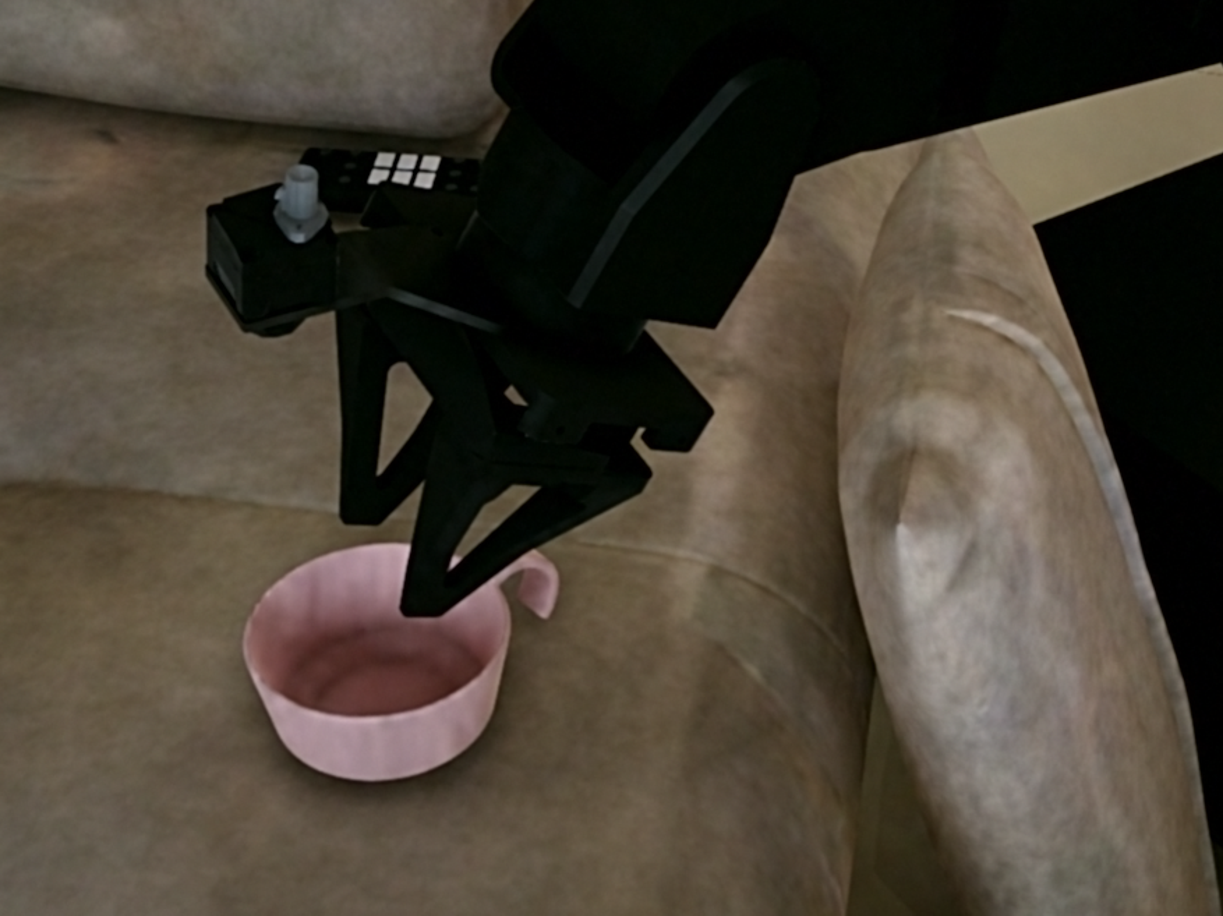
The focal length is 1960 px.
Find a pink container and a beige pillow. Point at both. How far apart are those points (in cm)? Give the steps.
Pink container: pixel (399, 681), depth ≈ 66.1 cm
Beige pillow: pixel (1007, 530), depth ≈ 66.0 cm
Gap across the image ≈ 21.1 cm
Depth gap = 66.1 - 66.0 = 0.1 cm
Straight-line distance = √(gap across the image² + depth gap²) = √(21.1² + 0.1²) = 21.1 cm
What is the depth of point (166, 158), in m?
0.94
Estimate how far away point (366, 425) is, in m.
0.57
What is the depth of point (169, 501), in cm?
74.0
